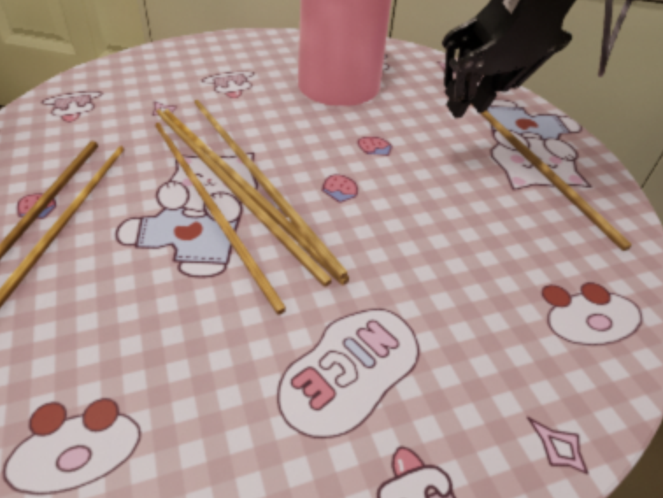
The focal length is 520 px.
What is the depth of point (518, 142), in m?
0.468
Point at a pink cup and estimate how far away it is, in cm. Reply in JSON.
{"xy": [358, 9], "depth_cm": 45.1}
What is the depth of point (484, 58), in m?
0.340
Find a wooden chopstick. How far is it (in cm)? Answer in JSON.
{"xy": [171, 144], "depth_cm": 45.5}
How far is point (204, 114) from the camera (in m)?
0.492
